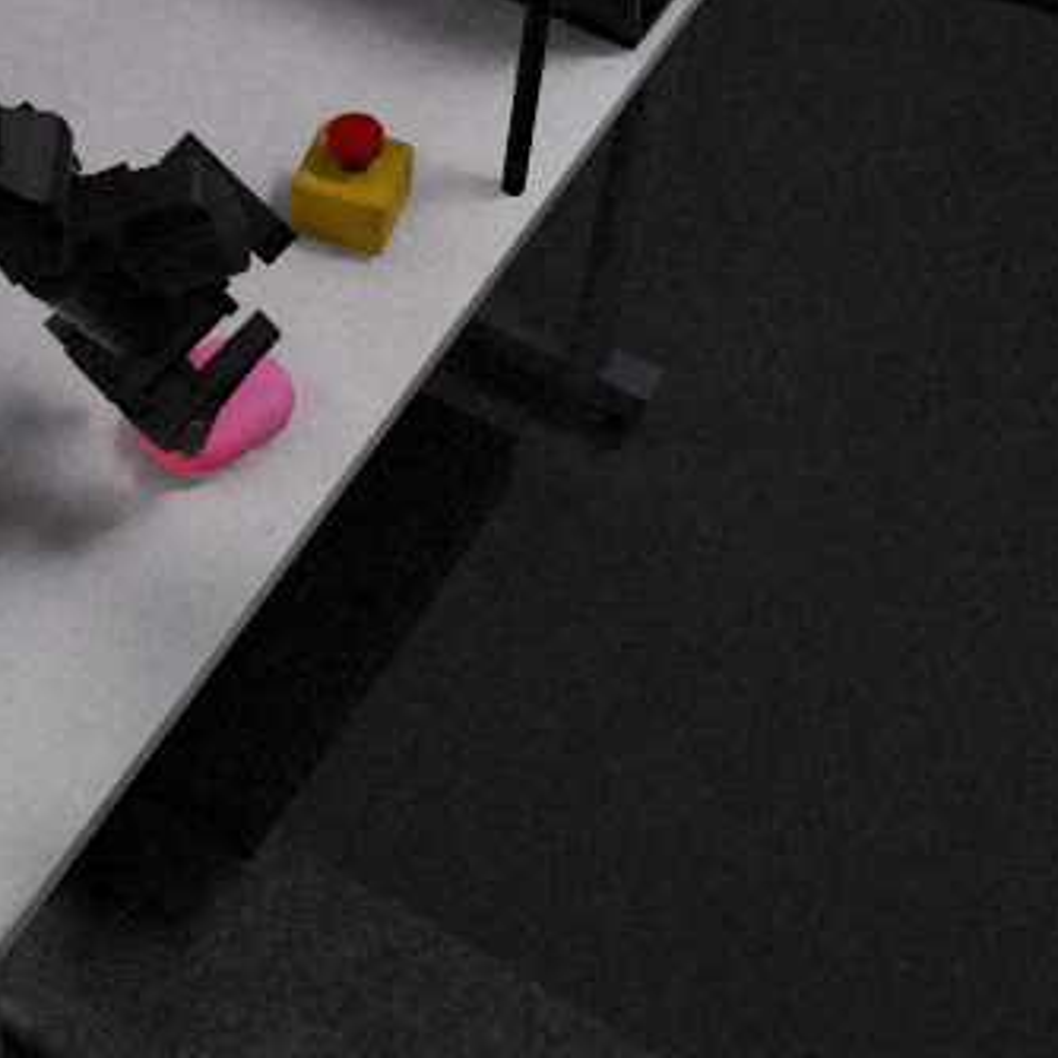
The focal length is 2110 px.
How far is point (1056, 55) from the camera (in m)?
2.839
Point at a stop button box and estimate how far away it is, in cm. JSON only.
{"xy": [350, 163], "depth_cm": 144.8}
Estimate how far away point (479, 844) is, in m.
2.020
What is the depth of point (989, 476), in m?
2.359
